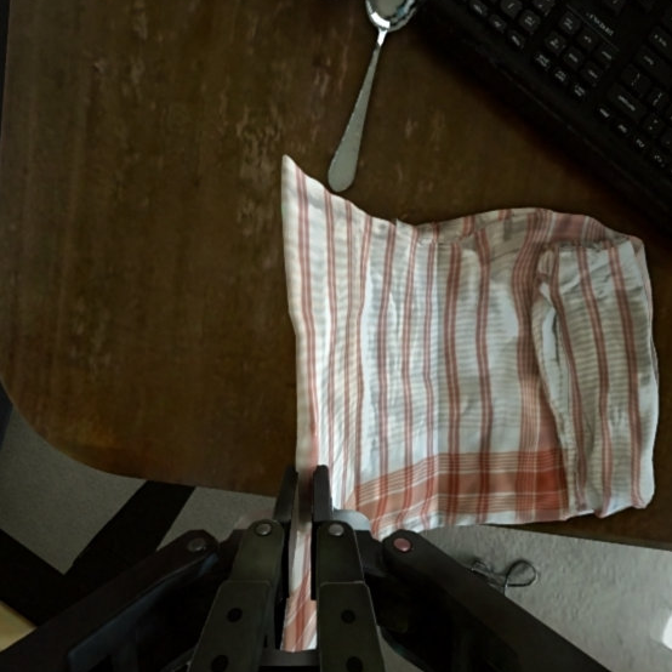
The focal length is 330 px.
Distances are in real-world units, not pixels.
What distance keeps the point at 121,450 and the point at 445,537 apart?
1.235 meters

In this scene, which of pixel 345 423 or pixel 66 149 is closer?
pixel 345 423

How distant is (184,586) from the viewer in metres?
0.087

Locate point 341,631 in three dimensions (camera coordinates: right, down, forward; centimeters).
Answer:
(0.1, 5.8, 6.6)

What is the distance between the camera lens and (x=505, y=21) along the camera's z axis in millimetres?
254

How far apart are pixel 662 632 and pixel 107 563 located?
189.7 cm

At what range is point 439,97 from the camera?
278mm

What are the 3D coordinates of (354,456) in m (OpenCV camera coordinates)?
(0.013, 0.088, 0.243)

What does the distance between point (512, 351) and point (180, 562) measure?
29.7 centimetres

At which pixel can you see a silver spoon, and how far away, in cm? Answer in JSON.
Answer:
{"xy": [385, 0], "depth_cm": 26.3}

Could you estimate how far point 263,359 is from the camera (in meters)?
0.294

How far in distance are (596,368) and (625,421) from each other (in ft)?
0.189

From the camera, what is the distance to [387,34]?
0.269 m

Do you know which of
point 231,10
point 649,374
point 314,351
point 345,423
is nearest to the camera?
point 314,351

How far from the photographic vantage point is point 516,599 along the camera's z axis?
1243 millimetres

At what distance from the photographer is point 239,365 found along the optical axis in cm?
29.3

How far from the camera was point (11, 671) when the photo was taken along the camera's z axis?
0.196 ft
